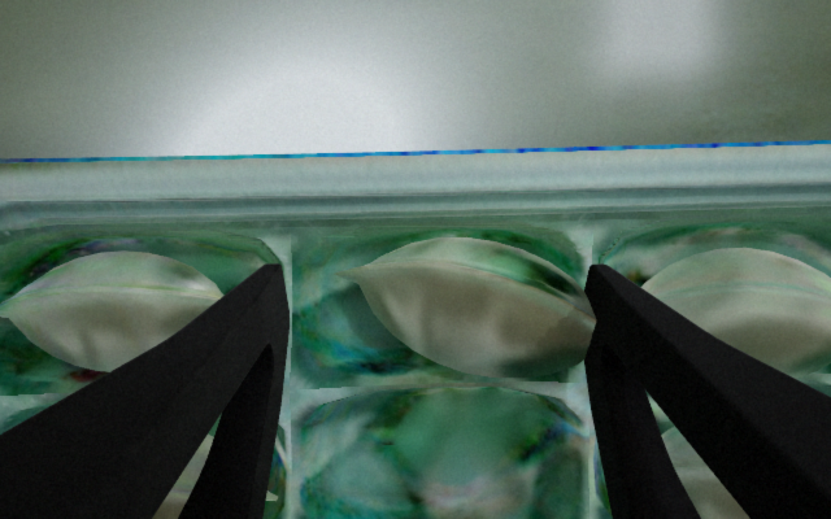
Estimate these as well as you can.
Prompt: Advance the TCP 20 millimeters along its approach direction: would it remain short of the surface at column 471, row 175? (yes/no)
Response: No

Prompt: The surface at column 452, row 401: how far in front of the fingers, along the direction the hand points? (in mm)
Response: Estimated 5 millimeters.

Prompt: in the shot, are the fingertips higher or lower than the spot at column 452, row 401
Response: The fingertips are higher in the shot.

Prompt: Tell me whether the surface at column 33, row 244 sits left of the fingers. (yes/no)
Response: Yes

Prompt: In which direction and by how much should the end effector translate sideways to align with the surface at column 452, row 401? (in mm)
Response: From here, 5 millimeters right.

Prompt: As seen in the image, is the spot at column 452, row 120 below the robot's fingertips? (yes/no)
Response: No.

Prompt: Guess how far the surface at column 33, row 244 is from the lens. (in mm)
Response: Looks like 133 millimeters.

